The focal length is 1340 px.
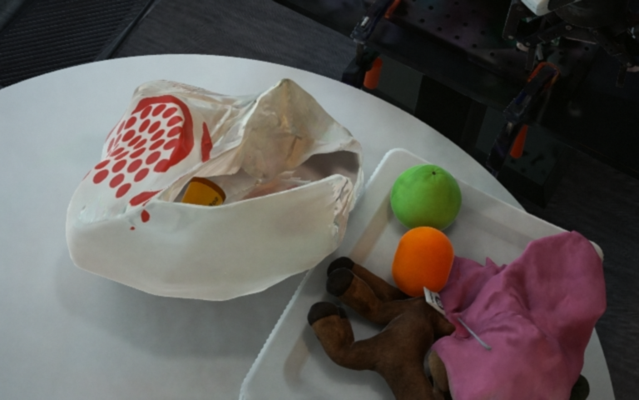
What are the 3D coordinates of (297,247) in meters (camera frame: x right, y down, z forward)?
(-0.022, 0.048, 1.345)

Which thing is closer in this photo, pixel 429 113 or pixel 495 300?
pixel 495 300

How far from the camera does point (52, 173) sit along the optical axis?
166.3 centimetres

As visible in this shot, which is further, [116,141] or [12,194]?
[12,194]

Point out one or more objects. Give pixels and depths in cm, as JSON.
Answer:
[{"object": "pink cloth", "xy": [512, 319], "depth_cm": 134.3}, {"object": "white bag", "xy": [281, 230], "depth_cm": 132.7}, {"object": "orange fruit", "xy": [425, 251], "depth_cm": 138.1}, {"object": "round green fruit", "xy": [438, 201], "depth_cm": 142.9}, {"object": "brown plush toy", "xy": [383, 298], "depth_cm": 140.6}]

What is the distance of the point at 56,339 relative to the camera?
1.548m

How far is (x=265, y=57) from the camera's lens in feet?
9.045

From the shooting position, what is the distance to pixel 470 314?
1388mm

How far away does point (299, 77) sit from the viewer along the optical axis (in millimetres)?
1768

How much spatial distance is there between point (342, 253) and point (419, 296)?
10.2 cm

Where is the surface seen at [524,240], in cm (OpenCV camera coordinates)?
(22.7, 4.5, 147.9)

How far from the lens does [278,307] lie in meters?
1.590

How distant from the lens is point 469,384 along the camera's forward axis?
1.312 m

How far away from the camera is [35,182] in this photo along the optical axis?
1654mm

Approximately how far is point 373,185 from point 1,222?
0.465 metres

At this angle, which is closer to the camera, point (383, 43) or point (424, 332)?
point (424, 332)

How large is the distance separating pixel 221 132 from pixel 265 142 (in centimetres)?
6.2

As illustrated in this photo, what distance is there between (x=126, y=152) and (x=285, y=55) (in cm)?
132.3
